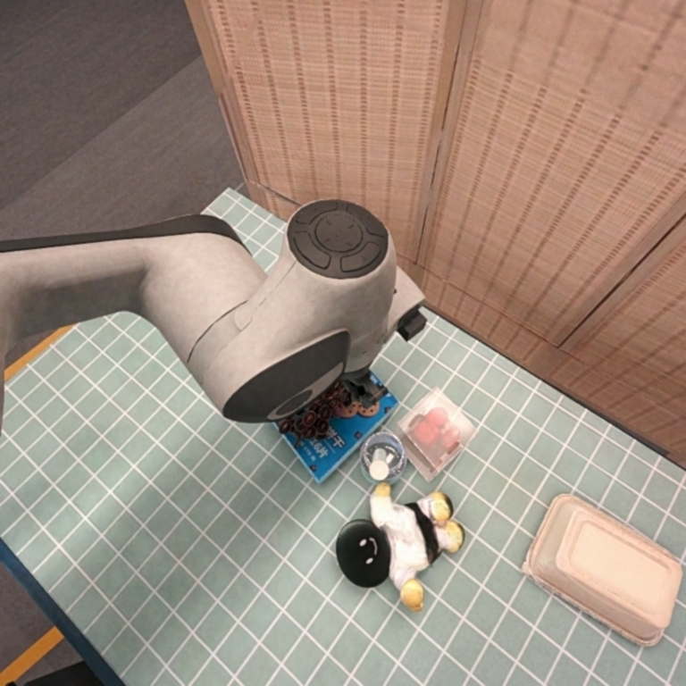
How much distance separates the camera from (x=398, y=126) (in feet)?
3.288

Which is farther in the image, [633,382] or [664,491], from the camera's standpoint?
[633,382]

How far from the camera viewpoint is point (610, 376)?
1.264 m

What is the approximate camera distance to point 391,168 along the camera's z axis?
43.88 inches

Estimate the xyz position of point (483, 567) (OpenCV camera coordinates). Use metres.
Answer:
(0.195, 0.311, 0.626)

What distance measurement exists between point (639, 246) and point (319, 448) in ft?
2.438

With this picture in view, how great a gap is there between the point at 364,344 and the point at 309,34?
0.745 m

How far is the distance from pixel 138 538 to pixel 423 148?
960mm

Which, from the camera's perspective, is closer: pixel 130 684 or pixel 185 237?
pixel 185 237

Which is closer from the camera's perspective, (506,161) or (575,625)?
(575,625)

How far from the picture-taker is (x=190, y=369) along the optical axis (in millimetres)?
331

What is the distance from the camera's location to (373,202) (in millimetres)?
1234

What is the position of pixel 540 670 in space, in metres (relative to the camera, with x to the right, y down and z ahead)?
(0.251, 0.416, 0.575)

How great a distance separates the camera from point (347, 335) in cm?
33.3

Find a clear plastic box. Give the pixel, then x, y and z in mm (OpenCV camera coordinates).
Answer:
[427, 434], at (112, 122, 602)

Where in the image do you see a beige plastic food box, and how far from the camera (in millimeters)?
(594, 557), 577 millimeters

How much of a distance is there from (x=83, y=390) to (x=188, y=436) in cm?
20.8

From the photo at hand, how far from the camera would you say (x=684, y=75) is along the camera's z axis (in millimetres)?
642

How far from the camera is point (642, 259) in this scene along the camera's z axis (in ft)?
2.971
